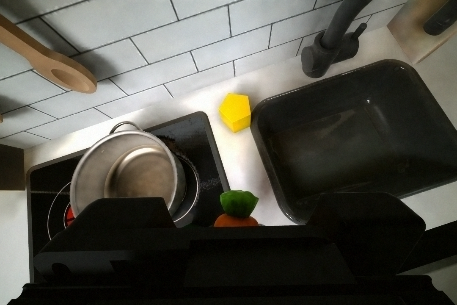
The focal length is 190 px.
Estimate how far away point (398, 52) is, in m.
0.271
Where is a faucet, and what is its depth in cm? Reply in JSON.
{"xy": [312, 53], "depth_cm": 23.5}
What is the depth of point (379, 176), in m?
0.289
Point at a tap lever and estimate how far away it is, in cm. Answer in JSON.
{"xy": [355, 40], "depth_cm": 23.4}
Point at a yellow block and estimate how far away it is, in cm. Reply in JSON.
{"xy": [235, 112], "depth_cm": 22.7}
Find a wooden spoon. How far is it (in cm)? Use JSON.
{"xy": [81, 78], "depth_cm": 17.3}
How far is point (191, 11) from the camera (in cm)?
17.2
